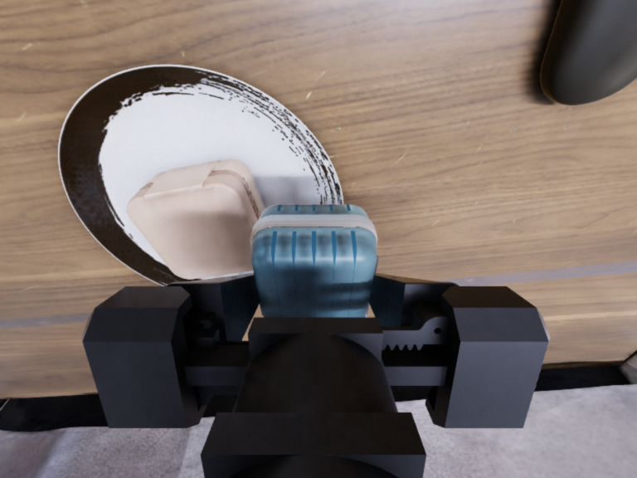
- the point at <261, 88> z-depth: 21.3 cm
- the point at <60, 186> vs the pink jewelry box seen at <221, 211> closest: The pink jewelry box seen at <221, 211>
- the point at <569, 465> vs the point at <343, 135> closest: The point at <343, 135>
- farther target (the point at <500, 474>, the point at <380, 5>): The point at <500, 474>
- distance from camera to the point at <265, 78>: 20.9 cm
- line length the pink jewelry box seen at <221, 211> to the point at <261, 88>: 10.1 cm
